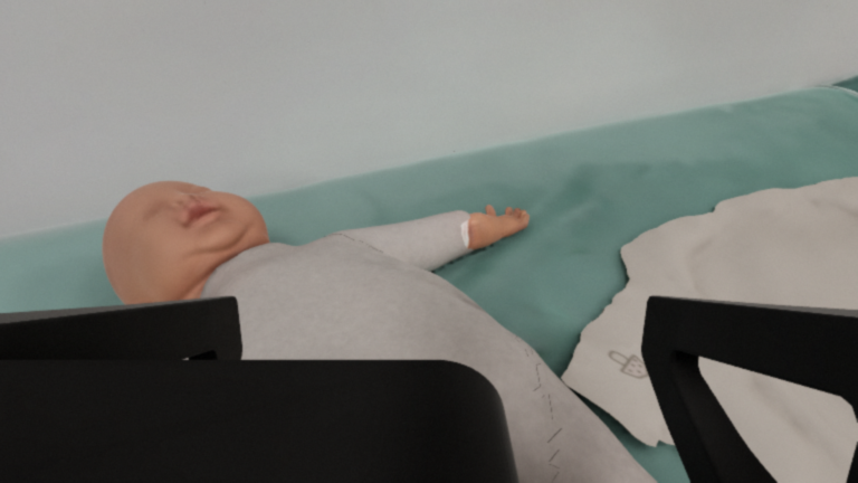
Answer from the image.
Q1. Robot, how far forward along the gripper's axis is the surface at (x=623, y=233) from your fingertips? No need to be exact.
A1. about 37cm

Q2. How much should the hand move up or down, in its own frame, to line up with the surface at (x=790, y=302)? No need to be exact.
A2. down by 12cm

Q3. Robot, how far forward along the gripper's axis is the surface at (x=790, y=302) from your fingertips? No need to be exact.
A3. about 27cm

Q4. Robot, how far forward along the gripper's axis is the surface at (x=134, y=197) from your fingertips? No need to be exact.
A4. about 25cm

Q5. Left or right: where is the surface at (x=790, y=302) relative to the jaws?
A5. right

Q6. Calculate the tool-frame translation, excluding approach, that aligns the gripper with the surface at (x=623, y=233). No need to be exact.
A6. right by 17cm; down by 10cm

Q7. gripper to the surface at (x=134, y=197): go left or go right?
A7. left

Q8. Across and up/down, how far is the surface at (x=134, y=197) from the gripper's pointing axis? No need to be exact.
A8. left by 19cm; down by 4cm

